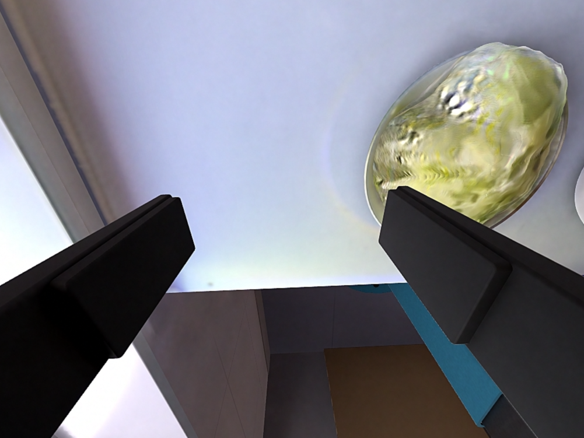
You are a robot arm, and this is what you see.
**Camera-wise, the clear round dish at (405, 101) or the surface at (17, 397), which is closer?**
surface at (17, 397)

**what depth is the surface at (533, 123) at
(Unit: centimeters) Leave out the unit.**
15.6

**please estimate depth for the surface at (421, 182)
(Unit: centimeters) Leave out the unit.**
18.7

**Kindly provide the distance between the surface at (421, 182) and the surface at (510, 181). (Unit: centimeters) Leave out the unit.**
6.9

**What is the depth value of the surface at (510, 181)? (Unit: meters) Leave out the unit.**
0.173

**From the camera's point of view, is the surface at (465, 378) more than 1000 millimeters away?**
Nope.

